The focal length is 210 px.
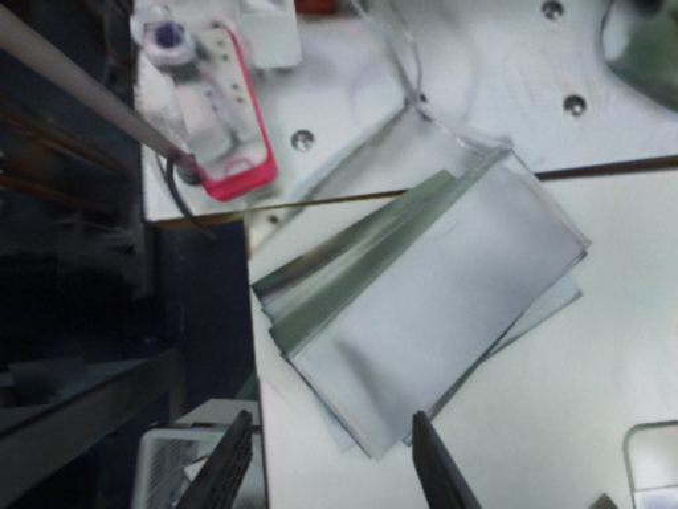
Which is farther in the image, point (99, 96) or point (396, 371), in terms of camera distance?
point (396, 371)

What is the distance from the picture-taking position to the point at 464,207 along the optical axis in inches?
8.19

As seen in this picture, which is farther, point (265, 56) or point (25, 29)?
point (265, 56)

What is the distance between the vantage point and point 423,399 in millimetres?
194

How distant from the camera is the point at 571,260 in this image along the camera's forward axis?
205 millimetres

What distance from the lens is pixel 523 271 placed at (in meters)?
0.20

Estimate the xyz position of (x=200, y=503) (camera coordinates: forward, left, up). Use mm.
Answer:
(71, 46, -82)

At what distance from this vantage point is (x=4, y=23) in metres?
0.09

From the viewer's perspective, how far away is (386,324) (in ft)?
0.65

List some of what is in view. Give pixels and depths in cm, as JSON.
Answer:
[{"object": "grey pole", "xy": [37, 45], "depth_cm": 10.3}, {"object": "white block", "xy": [280, 40], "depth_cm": 20.9}]

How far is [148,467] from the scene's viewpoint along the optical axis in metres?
0.41

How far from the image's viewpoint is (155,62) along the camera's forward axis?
191 mm

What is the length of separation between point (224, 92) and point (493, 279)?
31.1cm

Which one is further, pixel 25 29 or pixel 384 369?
pixel 384 369

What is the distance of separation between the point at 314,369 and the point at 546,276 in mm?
235

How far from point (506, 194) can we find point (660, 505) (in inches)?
13.03

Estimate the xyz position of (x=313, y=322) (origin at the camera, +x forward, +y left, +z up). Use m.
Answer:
(0.202, 0.024, -0.064)

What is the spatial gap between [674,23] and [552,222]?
0.757 ft
